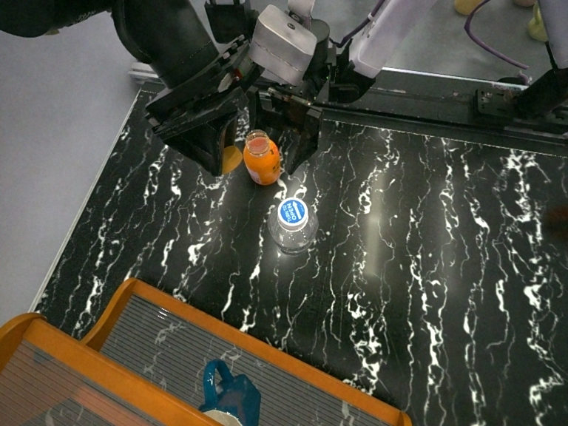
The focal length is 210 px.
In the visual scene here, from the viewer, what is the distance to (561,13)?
0.28 meters

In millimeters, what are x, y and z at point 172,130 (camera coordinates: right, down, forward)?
(-103, -77, 198)

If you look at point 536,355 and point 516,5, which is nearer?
point 536,355

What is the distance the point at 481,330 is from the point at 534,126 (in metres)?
0.44

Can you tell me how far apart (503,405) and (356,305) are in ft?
0.84

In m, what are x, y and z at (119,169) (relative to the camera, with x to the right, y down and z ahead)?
(-0.363, -0.095, 0.471)

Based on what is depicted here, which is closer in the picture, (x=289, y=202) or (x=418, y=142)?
(x=289, y=202)

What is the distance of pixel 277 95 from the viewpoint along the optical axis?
36.8 cm

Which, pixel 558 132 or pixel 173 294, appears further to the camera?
pixel 558 132

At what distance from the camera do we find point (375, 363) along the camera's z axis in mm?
352

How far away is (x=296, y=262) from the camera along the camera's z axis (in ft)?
1.32

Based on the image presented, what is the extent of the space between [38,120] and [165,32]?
441mm

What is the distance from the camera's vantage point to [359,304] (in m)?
0.38

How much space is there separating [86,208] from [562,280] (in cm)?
91.7

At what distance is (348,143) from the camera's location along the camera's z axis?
1.535 feet

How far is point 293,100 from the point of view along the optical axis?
351 millimetres

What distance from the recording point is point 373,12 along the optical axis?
0.31 m
